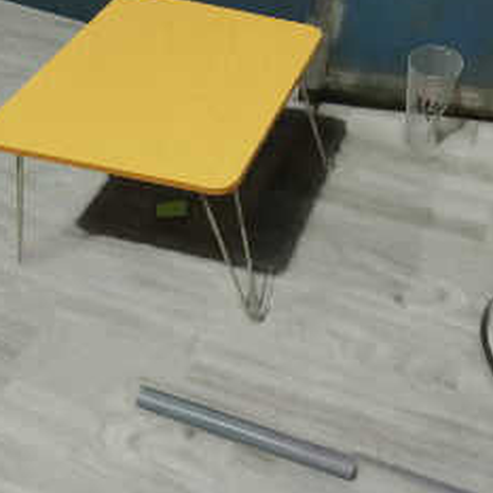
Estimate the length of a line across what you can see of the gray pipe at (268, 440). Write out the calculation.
Actual size: about 32.1 cm
Opposite edges: (135, 394), (353, 469)
Apparent size = sqrt((353 - 135)^2 + (469 - 394)^2) = 231 px
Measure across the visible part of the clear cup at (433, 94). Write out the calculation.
Actual size: about 8.3 cm
Opposite edges: (406, 93), (450, 96)
Apparent size = sqrt((450 - 406)^2 + (96 - 93)^2) = 44 px
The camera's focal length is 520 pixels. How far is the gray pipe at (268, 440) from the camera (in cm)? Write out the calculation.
Depth = focal length * actual size / apparent size = 520 * 32.1 / 231 = 72.3 cm
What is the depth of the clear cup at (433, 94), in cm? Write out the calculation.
Depth = focal length * actual size / apparent size = 520 * 8.3 / 44 = 98.1 cm
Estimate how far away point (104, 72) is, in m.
0.750
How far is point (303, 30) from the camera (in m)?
0.833
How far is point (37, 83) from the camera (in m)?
0.730
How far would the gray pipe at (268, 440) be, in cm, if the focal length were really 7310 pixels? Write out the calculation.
Depth = focal length * actual size / apparent size = 7310 * 32.1 / 231 = 1015.8 cm
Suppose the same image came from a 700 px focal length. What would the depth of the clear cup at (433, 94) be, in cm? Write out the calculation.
Depth = focal length * actual size / apparent size = 700 * 8.3 / 44 = 132.0 cm
